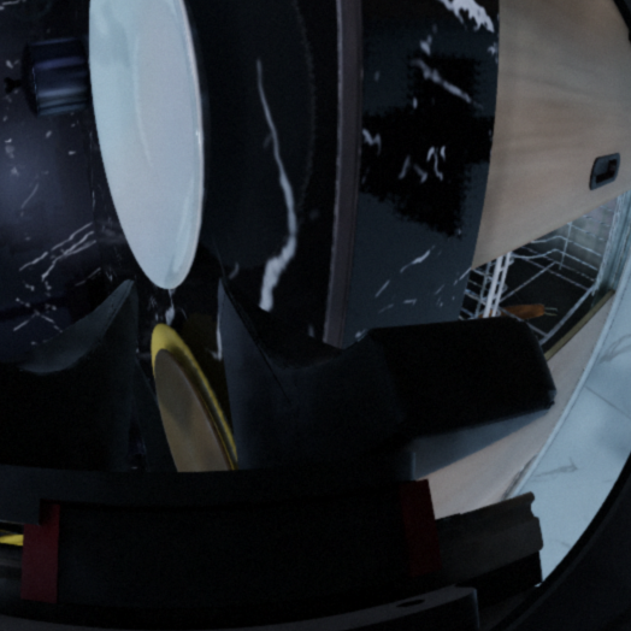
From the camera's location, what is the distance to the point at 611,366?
827mm

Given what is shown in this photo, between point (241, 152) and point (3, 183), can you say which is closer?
point (241, 152)

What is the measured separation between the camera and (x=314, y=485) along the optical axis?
31 mm

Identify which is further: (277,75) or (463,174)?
(463,174)

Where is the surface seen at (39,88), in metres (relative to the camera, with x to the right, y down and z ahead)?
(-0.316, -0.268, 0.396)

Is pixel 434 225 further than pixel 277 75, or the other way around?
pixel 434 225

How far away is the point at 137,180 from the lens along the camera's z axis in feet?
0.998

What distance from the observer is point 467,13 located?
5.66 inches

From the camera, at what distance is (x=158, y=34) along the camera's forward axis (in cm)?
20.7

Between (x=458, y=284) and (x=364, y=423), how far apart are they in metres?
0.196

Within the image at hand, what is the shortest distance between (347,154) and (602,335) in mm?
867

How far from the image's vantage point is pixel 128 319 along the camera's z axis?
11.9cm

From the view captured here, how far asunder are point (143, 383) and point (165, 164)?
22.99 inches

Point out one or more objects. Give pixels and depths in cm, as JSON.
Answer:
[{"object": "dark lidded pot", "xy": [51, 58], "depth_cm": 39.0}, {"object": "white wire dish rack", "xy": [564, 319], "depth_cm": 60.1}]

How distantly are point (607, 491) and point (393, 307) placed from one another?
1.063 m

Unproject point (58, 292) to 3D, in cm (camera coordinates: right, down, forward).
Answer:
(-44.2, -3.3, 67.3)

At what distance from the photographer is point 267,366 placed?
7.9cm

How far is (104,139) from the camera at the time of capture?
31.4 cm
